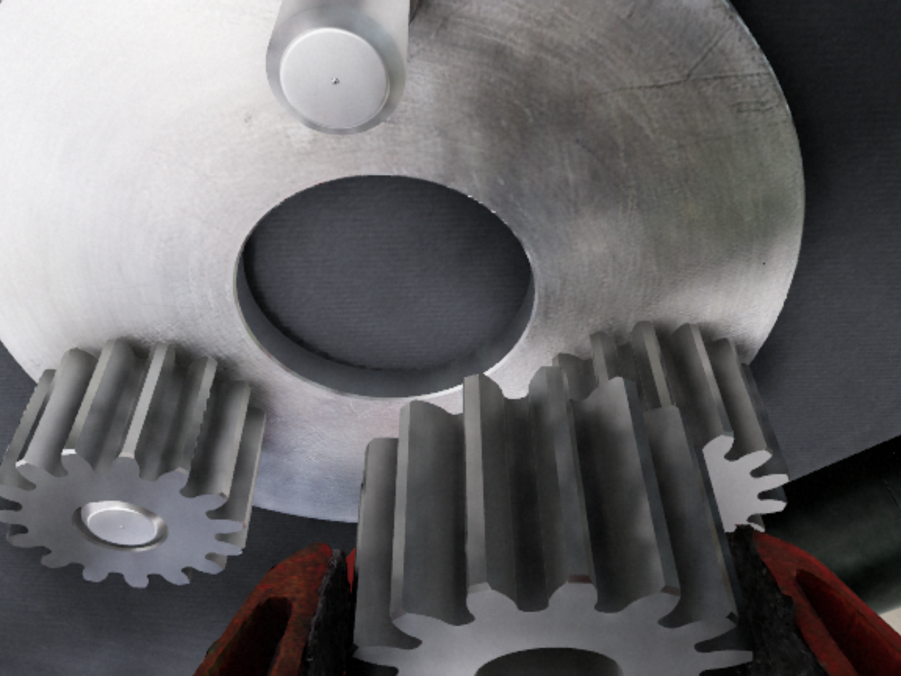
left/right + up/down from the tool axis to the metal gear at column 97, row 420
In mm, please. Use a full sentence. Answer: The lateral and vertical move bringing the gripper in line with the metal gear at column 97, row 420 is 67 mm to the left and 3 mm up.
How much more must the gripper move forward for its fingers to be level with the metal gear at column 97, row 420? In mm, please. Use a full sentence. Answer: In the gripper's forward direction, the gap from the tips to the metal gear at column 97, row 420 measures 40 mm.
